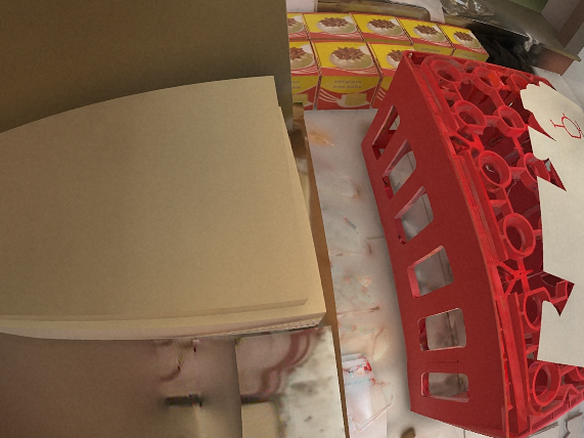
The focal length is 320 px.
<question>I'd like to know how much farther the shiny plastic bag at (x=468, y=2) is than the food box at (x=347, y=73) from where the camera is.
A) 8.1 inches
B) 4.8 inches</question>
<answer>B</answer>
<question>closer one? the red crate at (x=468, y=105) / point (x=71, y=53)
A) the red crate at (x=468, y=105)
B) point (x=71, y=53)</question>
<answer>B</answer>
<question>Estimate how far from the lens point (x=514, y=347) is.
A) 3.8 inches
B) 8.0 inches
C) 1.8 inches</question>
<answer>B</answer>
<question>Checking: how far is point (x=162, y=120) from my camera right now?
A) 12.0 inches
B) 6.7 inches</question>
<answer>B</answer>
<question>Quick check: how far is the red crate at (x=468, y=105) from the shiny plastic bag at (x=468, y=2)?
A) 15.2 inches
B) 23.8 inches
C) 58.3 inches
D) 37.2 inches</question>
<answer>B</answer>
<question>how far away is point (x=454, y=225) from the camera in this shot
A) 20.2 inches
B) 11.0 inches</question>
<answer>B</answer>
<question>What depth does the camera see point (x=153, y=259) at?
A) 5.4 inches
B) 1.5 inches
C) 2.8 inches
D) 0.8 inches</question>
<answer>A</answer>
